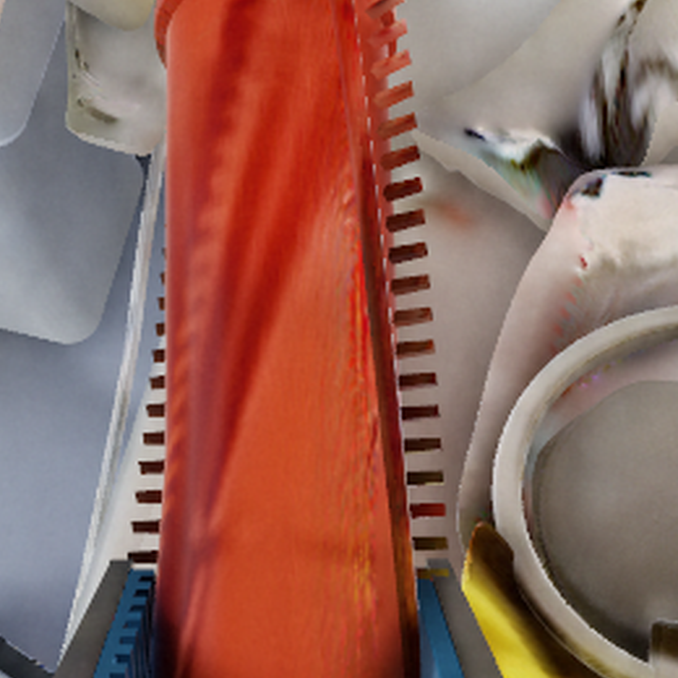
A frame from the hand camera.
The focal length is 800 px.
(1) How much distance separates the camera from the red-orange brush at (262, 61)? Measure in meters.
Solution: 0.128 meters
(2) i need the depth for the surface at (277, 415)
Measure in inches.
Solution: 4.4 inches
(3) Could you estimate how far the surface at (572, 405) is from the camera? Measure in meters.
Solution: 0.202 meters
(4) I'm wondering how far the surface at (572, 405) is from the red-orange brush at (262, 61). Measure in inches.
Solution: 4.6 inches
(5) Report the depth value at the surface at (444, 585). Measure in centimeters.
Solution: 11.8 centimeters
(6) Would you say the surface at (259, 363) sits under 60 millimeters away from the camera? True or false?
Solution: false
